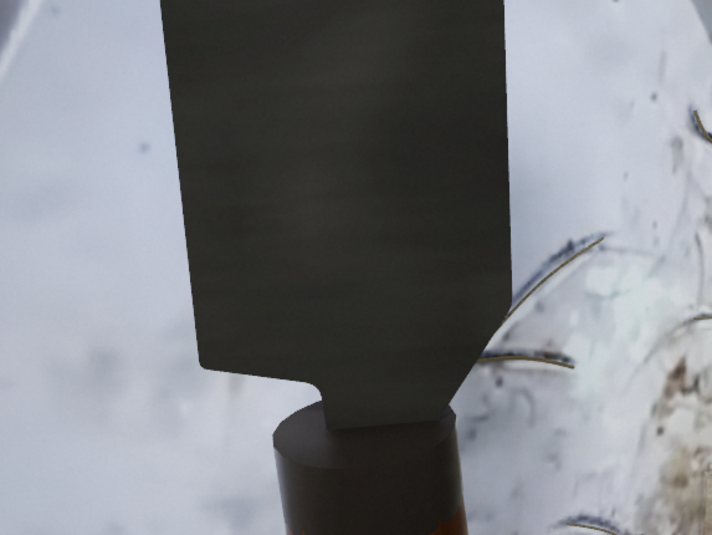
Need depth of pixel (455, 16) from the camera. Use cm. Just the number. -> 12
How far from the camera would you say pixel (251, 16) is (cm)? Just the number. -> 12
Under 17 cm from the camera, pixel (385, 419)? -> yes
Calculate the distance from pixel (385, 419) to pixel (344, 44). Use cm. Just the number. -> 6
In this picture, how far from the camera is pixel (370, 199) (cm)? Just the number. -> 12
Give me the depth of pixel (344, 44). Use cm. Just the number. -> 12
Distance of pixel (292, 494) from camera < 5 cm? -> no
